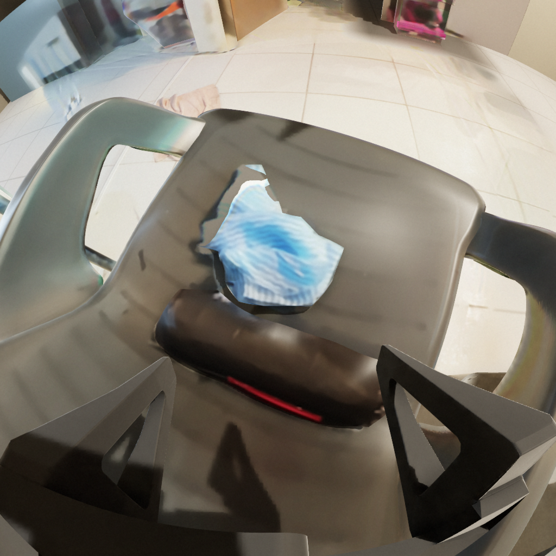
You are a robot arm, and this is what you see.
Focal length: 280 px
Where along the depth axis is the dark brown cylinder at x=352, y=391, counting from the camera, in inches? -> The depth is 8.9 in.
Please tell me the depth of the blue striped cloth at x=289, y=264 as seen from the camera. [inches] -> It's 10.5 in away.
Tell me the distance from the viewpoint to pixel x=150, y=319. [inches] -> Approximately 11.6 in.
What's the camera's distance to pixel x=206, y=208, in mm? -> I'd estimate 301 mm.
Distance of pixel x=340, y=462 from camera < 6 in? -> No
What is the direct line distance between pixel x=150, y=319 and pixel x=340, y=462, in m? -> Around 0.246 m.
